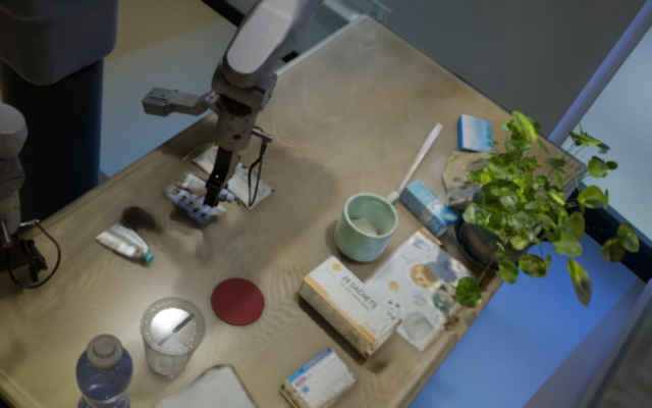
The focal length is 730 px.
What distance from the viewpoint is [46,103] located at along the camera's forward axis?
47.55 inches

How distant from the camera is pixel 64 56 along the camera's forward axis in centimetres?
113.8

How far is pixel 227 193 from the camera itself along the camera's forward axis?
124.7cm

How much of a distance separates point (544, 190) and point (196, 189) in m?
0.609

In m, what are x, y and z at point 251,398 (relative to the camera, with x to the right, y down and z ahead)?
(-0.114, 0.295, 1.108)

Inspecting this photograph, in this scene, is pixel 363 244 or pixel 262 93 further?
pixel 363 244

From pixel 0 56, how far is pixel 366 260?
0.698m

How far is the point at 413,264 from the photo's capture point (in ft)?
4.427

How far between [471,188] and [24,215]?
902 mm

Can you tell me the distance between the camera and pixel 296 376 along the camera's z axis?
1125mm

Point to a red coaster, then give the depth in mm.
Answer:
(232, 300), 1201 mm

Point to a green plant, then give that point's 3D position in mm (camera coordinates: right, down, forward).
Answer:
(500,223), at (297, 34, 1238)

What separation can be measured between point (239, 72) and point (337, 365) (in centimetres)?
48.4

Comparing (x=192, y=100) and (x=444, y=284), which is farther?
(x=444, y=284)

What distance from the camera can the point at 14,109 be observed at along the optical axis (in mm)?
788

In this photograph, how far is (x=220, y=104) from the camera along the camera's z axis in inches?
43.11

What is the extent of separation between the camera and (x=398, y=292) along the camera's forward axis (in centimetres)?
130.3

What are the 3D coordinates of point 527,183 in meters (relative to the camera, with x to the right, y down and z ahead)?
(0.374, -0.039, 1.355)

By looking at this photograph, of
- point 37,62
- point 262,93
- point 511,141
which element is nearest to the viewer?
point 262,93

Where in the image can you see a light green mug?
[369, 230]
